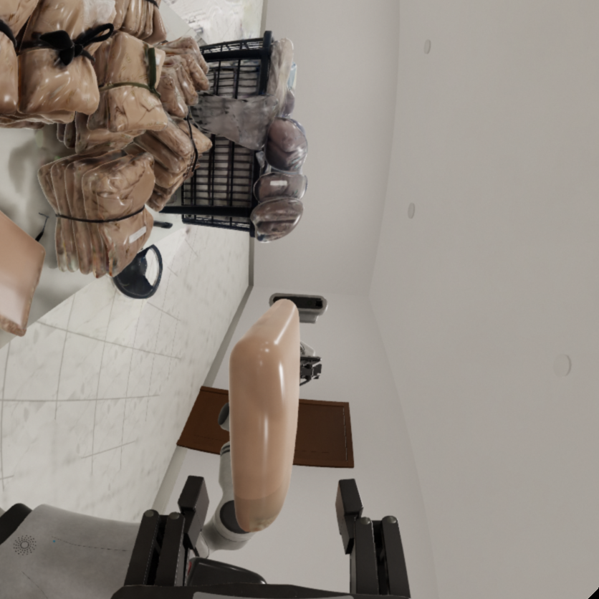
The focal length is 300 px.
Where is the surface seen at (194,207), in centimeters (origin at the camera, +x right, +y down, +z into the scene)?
(-27.4, -24.0, 72.1)

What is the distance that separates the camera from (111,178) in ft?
1.046

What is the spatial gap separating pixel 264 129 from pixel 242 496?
710 millimetres

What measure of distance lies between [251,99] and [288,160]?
18.0 centimetres

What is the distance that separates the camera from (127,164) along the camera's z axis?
0.351 m

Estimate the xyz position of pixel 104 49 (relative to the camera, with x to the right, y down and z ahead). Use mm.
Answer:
(-269, -348, 246)

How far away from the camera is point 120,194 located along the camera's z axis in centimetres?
33.4

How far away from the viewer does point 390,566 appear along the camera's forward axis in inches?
2.68

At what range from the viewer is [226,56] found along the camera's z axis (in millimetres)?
549

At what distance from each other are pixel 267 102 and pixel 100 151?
39.9 cm

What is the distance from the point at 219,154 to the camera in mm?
688

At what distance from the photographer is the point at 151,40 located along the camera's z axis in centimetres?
33.0

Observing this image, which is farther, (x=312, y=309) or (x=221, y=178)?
(x=221, y=178)

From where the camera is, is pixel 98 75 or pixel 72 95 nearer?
pixel 72 95

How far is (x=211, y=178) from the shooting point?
719 mm

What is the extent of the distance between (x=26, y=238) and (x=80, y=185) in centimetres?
10.8

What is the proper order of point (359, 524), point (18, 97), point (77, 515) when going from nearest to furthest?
point (359, 524) → point (18, 97) → point (77, 515)
